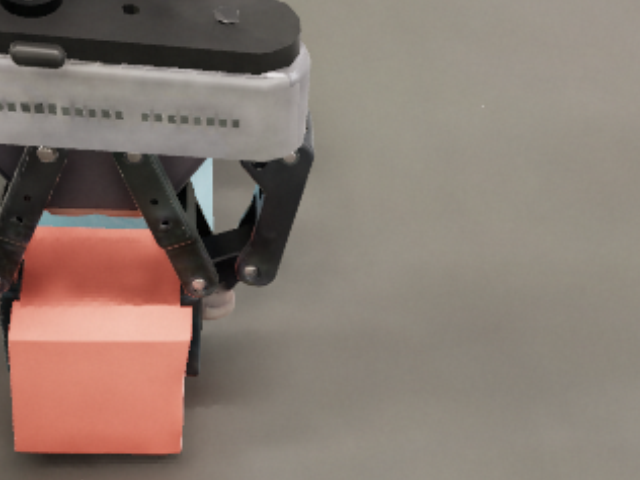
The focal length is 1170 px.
further back: pixel (624, 163) or the red block at (73, 363): pixel (624, 163)
farthest of pixel (630, 404) and pixel (27, 124): pixel (630, 404)
pixel (424, 454) z-depth (m): 0.443
